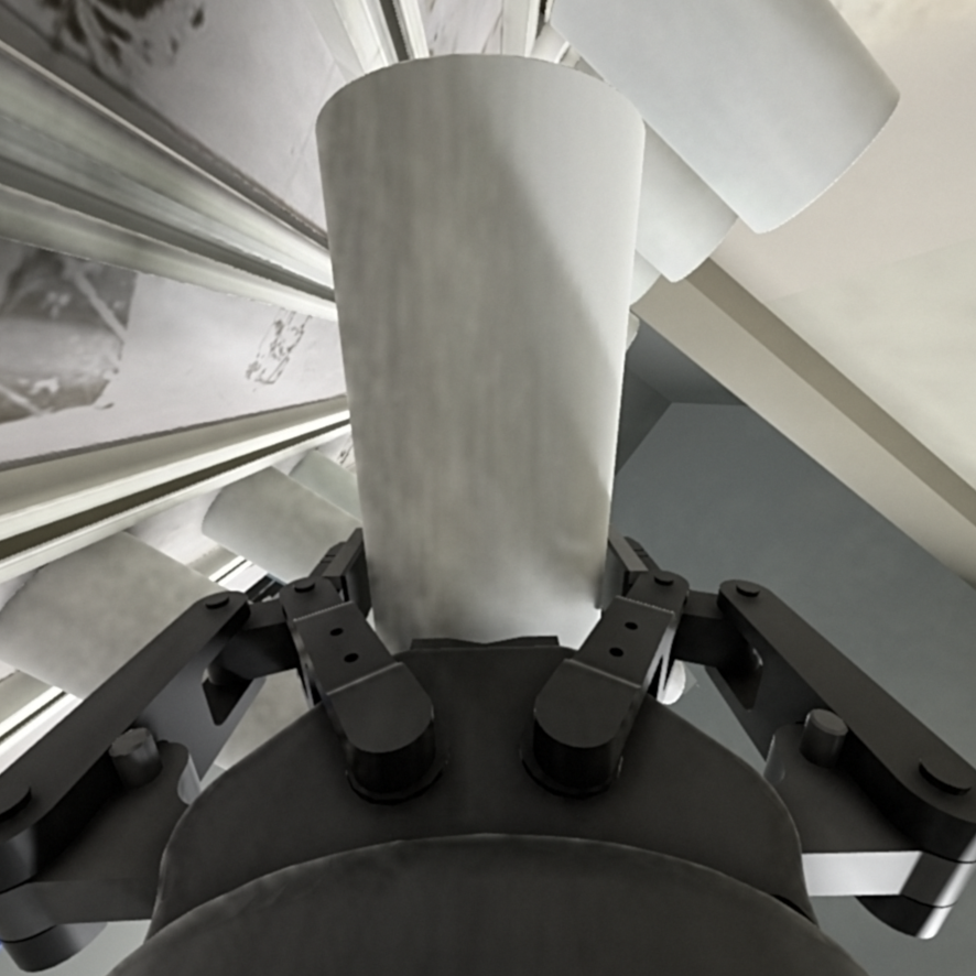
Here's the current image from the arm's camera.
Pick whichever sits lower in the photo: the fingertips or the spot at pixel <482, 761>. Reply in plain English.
The spot at pixel <482, 761> is lower in the photo.
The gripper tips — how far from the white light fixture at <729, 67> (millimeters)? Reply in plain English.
Approximately 250 millimeters.
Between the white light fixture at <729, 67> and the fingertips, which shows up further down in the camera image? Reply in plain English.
In the camera image, the fingertips appear further down.
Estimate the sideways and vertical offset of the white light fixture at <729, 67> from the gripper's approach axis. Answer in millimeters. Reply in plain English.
Go 115 millimeters right and 190 millimeters up.
